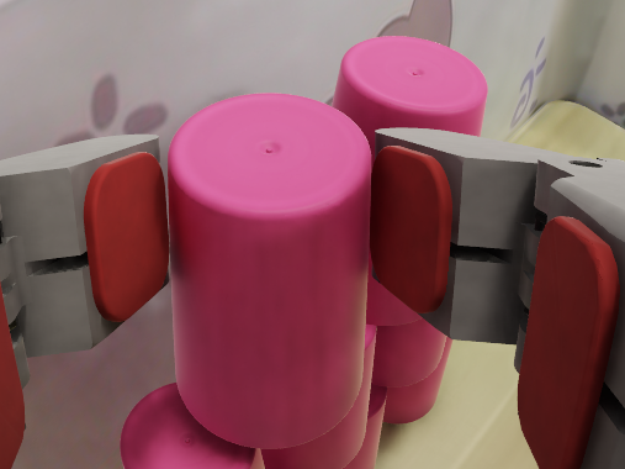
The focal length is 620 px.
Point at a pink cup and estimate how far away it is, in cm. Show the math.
Position in the image: (298, 328)
Opposite edges: (170, 270), (368, 270)
Size in the image = 368 − 170 = 198 px
Real size ≈ 4.6 cm
Distance from the camera = focal length × real size ÷ size in the image = 620 × 4.6 ÷ 198 = 14.4 cm
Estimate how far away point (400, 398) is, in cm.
35.7
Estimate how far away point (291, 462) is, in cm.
25.6
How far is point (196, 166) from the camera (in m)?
0.123
